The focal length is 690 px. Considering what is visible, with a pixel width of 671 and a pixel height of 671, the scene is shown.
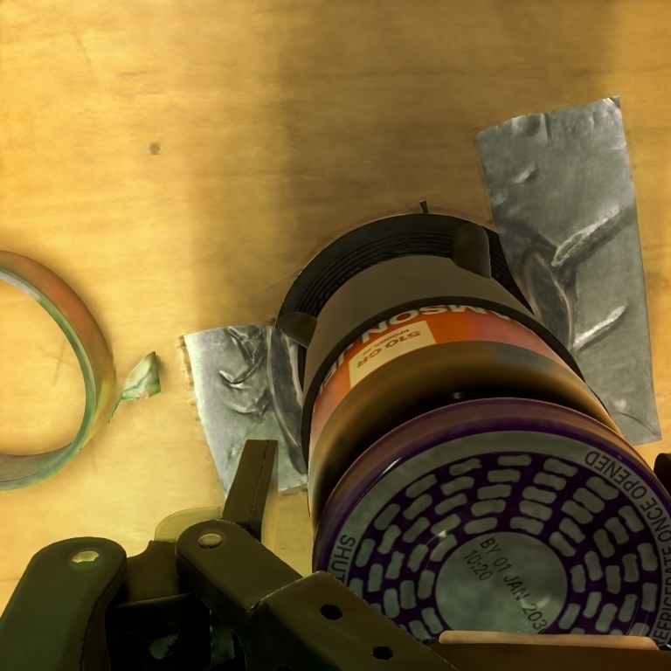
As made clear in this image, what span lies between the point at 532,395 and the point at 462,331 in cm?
2.8

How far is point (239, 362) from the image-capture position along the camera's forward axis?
0.252 m

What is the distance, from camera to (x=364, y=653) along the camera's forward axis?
81mm

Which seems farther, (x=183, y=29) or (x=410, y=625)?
(x=183, y=29)

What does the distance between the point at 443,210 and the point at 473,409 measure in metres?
0.133

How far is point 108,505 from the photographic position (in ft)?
0.878

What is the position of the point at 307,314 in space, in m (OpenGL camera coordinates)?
(-0.010, 0.007, -0.242)

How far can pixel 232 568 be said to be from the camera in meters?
0.102

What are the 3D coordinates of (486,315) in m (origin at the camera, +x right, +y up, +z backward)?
(0.037, 0.005, -0.169)

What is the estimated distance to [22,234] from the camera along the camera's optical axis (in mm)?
240

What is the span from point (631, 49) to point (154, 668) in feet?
0.730

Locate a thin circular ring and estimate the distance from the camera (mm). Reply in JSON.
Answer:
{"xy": [64, 297], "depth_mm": 233}

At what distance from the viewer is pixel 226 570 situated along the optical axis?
0.334ft

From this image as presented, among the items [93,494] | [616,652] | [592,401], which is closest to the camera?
[616,652]

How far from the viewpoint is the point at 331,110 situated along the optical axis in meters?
0.229

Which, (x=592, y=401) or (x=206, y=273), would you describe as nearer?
(x=592, y=401)

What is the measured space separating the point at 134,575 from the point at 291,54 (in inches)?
6.84

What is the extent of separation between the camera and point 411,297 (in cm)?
17.9
